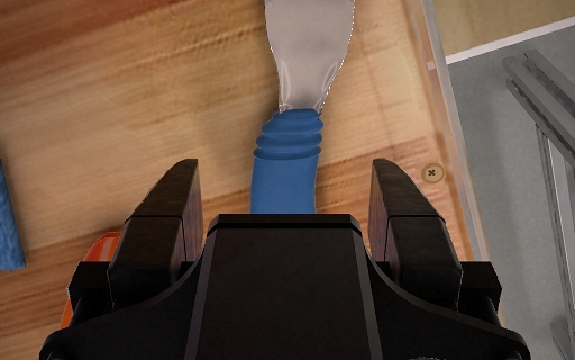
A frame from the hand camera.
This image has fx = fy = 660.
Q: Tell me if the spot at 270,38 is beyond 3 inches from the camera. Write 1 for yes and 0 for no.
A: 1
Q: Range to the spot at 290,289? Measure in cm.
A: 10.4 centimetres.
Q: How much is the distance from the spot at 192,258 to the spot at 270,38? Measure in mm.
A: 66 millimetres.
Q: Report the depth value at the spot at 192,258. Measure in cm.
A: 17.7 centimetres.
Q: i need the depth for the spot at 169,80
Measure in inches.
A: 7.9 inches.
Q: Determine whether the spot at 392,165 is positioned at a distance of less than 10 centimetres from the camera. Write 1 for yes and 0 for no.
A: 0
